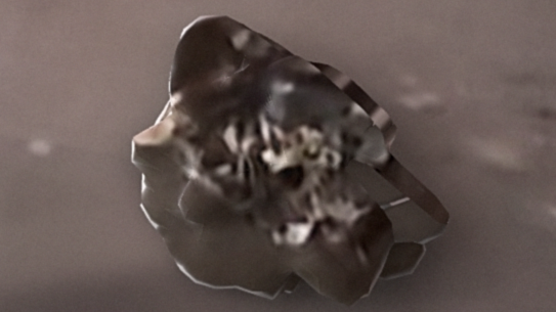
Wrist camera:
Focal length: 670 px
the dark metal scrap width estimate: 10.4 cm
